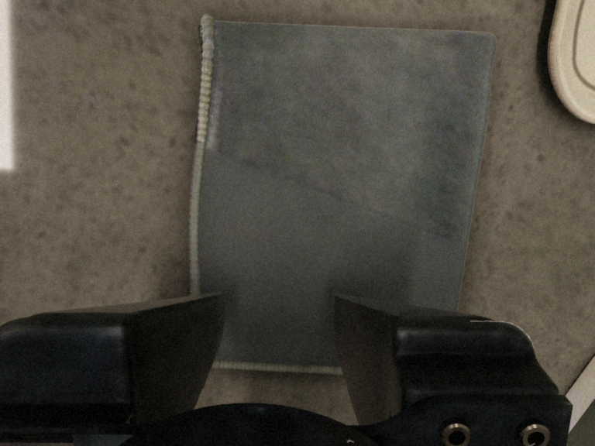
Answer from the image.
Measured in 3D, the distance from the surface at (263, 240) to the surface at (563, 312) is 0.19 m.
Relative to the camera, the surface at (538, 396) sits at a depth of 0.09 m.
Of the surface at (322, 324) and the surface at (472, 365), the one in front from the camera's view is the surface at (472, 365).
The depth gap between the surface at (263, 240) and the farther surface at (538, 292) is 0.06 m.
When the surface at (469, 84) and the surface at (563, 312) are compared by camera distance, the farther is the surface at (563, 312).
